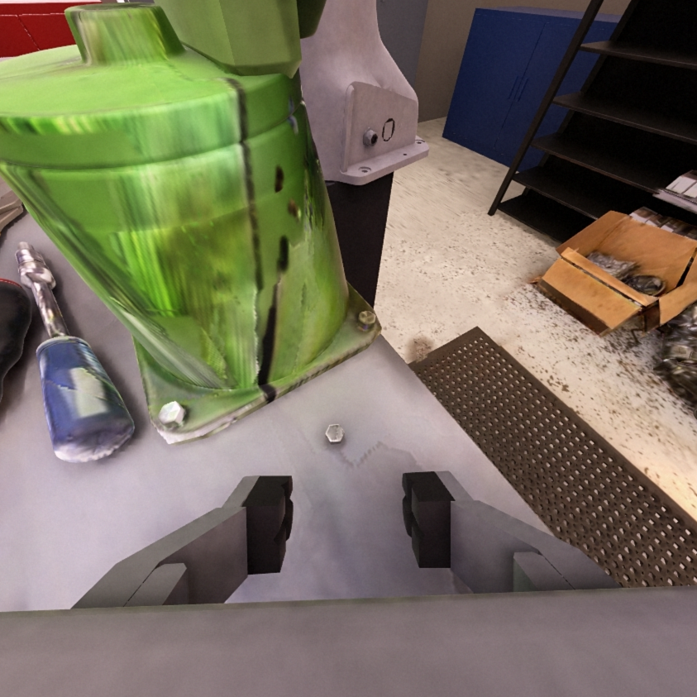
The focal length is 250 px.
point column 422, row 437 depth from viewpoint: 14.5 cm
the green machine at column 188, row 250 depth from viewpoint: 8.5 cm
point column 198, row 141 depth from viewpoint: 6.9 cm
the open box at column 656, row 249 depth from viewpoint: 122.7 cm
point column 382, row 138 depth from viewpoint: 31.9 cm
